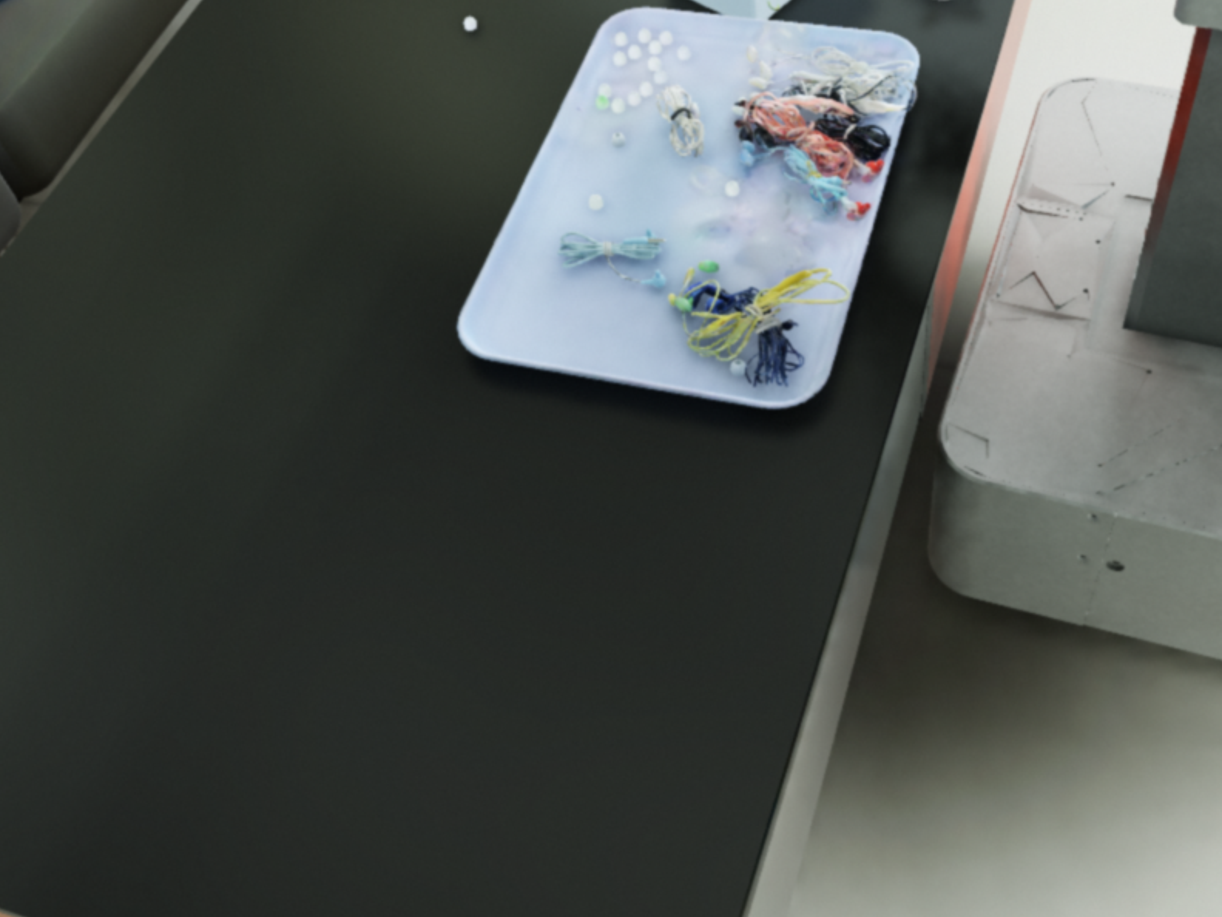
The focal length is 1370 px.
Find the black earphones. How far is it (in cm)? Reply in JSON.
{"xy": [866, 153], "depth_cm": 102.1}
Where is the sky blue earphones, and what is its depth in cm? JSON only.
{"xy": [804, 158], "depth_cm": 99.9}
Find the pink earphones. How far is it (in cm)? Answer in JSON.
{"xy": [823, 142], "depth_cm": 100.5}
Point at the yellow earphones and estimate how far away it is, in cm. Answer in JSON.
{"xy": [687, 304], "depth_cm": 94.2}
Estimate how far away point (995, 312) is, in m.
1.198
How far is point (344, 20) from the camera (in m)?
1.183
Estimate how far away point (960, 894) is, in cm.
115.1
